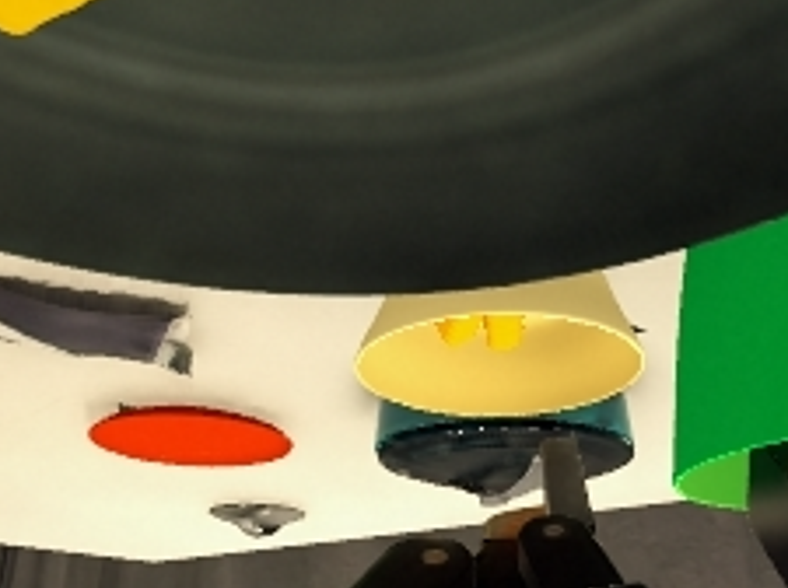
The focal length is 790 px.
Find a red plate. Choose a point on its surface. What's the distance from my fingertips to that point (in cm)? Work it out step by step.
Where the fingertips would meet: at (660, 476), depth ≈ 16.7 cm
Red plate: at (176, 428), depth ≈ 38.9 cm
Forward = object depth - fingertip depth = 38.9 - 16.7 = 22.2 cm
Right of the fingertips ≈ -18.4 cm
Down from the fingertips ≈ 0.9 cm
Distance = sqrt(forward^2 + right^2 + down^2) = sqrt(22.2^2 + (-18.4)^2 + 0.9^2) = 28.8 cm
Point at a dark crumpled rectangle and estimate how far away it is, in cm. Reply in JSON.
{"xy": [78, 334], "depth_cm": 27.7}
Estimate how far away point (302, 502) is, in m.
0.59
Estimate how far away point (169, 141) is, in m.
0.16
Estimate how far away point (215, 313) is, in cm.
27.5
